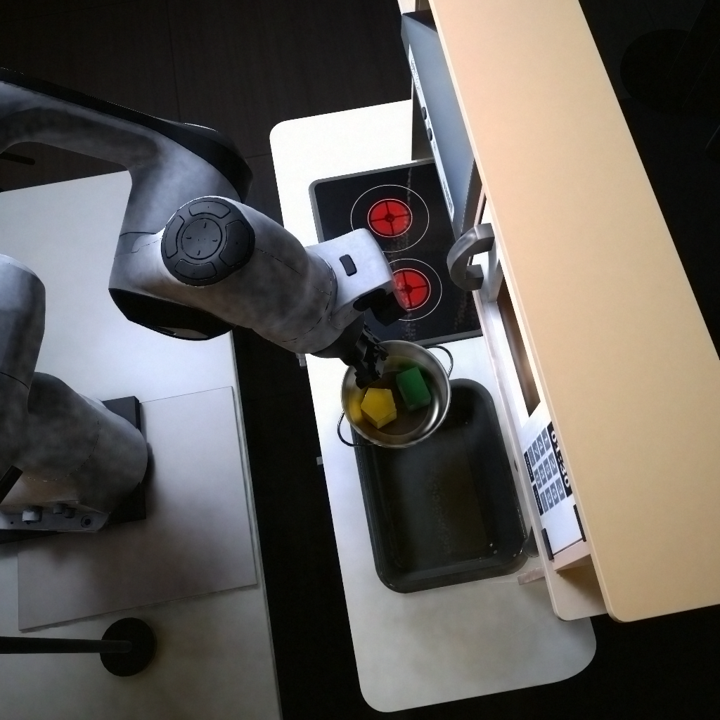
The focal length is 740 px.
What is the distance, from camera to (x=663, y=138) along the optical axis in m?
1.71

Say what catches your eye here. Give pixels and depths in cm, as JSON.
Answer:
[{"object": "green block", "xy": [415, 386], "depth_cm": 83.2}, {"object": "yellow block", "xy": [383, 410], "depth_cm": 82.1}]

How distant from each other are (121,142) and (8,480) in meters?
0.27

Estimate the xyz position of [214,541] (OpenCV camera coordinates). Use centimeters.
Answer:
(-19.4, 24.1, 98.2)

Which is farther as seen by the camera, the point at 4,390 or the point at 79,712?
the point at 79,712

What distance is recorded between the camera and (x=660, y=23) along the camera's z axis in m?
1.85

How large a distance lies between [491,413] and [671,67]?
1.25 meters

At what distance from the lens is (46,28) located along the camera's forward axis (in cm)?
190.7

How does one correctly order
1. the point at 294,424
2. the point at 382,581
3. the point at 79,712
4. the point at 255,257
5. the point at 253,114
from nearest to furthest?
the point at 255,257
the point at 382,581
the point at 79,712
the point at 294,424
the point at 253,114

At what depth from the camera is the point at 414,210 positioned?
40.17 inches

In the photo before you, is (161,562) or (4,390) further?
(161,562)

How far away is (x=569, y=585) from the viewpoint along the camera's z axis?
0.58 metres

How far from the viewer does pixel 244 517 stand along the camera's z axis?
993 millimetres

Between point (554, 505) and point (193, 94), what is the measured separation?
5.164ft

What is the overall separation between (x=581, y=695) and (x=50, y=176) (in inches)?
62.04

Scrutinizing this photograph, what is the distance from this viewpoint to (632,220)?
1.800 ft

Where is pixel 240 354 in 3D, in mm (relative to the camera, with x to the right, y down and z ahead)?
(-251, -13, 1556)

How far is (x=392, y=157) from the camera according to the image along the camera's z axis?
1.06 meters
